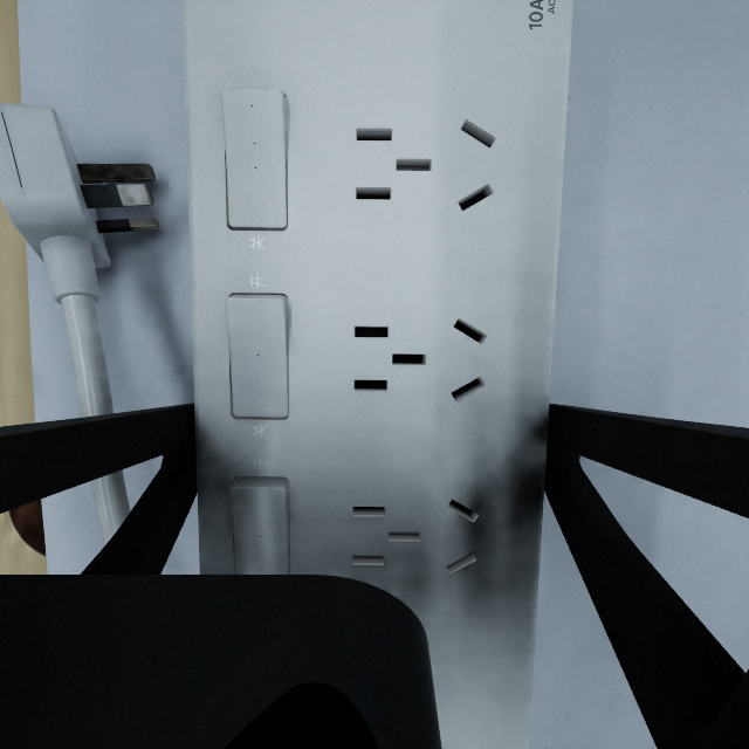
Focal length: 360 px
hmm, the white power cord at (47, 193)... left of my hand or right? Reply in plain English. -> The white power cord at (47, 193) lies to the gripper's left.
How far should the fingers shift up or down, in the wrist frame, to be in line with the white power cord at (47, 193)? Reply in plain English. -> To bring the jaws onto the white power cord at (47, 193) vertically in the wrist view, the gripper should travel 5.9 cm up.
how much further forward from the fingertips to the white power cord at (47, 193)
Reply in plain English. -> Ignoring sideways offset, the white power cord at (47, 193) is ahead of the fingertips along the tool axis by 1.6 cm.
